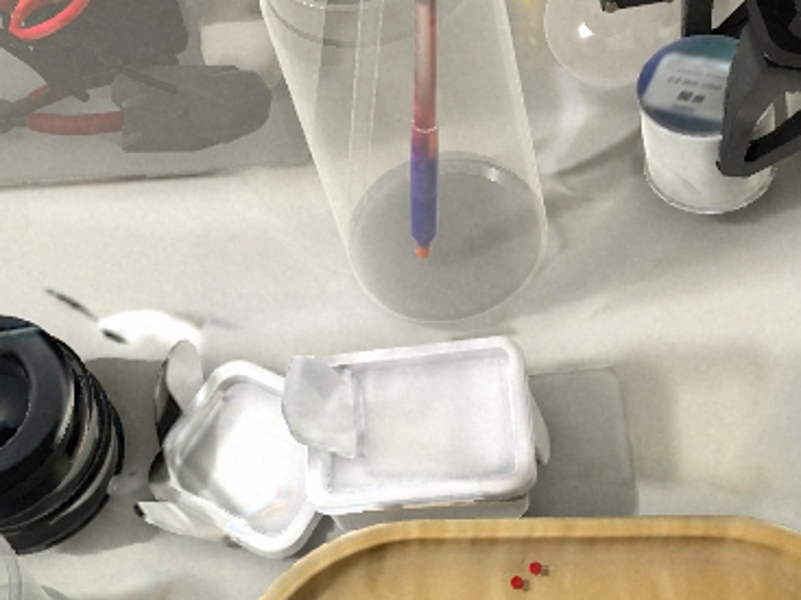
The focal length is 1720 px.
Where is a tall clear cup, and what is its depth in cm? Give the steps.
Pixel: (426, 166)
Edge pixels: (299, 121), (513, 50)
Apparent span = sqrt((513 - 299)^2 + (121 - 50)^2) = 225 px
Actual span: about 7.3 cm
Distance from the camera = focal length * actual span / apparent span = 1720 * 7.3 / 225 = 55.8 cm
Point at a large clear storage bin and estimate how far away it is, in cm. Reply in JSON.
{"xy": [129, 73], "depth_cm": 65.5}
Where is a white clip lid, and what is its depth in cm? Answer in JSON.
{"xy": [206, 437], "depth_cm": 63.1}
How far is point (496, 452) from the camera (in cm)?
56.5
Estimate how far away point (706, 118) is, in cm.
60.4
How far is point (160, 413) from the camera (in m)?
0.628
